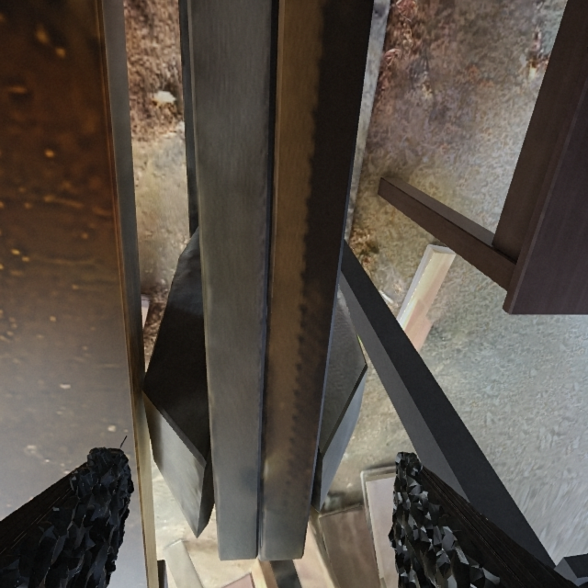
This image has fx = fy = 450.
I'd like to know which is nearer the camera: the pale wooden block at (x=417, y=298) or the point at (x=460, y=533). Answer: the point at (x=460, y=533)
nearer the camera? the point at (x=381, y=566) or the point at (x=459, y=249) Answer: the point at (x=459, y=249)
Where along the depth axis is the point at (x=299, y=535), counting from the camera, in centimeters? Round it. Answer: around 17cm
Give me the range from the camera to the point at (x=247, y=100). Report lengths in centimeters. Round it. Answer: around 10cm
